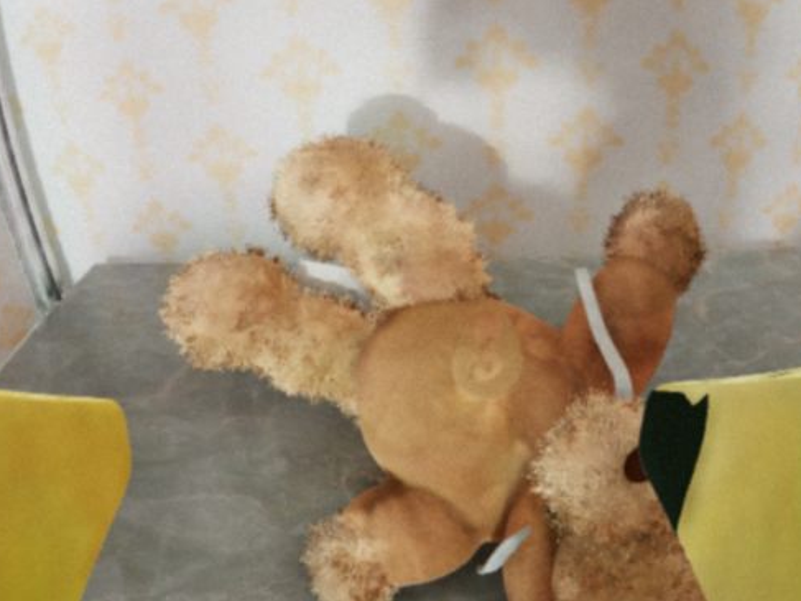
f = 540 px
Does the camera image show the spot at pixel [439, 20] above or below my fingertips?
The spot at pixel [439, 20] appears above the fingertips in the camera image.

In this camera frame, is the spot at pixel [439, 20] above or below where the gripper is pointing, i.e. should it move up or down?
I'd say up.

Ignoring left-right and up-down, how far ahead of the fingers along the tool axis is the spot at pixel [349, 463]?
16.2cm forward.

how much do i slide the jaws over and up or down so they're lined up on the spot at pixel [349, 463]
Correction is 0.8cm left and 9.6cm down.

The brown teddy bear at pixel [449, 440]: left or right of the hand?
I'm going with right.

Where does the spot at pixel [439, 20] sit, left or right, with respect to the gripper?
Right!

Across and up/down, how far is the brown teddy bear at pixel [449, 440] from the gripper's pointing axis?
It's 3.0cm right and 5.2cm down in the gripper's frame.

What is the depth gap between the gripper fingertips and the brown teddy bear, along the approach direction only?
I'd say 10.0cm.

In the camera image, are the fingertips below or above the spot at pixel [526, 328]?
In the camera image, the fingertips are below the spot at pixel [526, 328].

